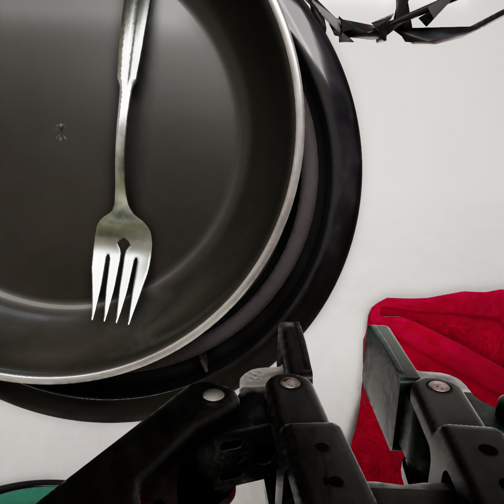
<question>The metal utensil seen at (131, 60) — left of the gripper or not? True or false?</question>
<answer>True.</answer>
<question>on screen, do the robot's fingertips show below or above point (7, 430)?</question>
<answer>Above.</answer>
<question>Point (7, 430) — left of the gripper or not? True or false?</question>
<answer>True.</answer>
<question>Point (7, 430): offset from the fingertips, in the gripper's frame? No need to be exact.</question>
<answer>15 centimetres left, 8 centimetres down, 8 centimetres forward.</answer>
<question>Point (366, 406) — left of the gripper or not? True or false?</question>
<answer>False.</answer>
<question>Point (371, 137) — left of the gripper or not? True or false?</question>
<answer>False.</answer>
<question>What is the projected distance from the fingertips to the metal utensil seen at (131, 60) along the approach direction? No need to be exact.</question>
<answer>7 centimetres.</answer>
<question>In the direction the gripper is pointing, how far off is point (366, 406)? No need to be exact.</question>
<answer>7 centimetres.</answer>
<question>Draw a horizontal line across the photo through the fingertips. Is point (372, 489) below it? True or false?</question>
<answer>True.</answer>
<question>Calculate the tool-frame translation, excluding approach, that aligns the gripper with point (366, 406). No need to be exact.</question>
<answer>3 centimetres right, 7 centimetres down.</answer>
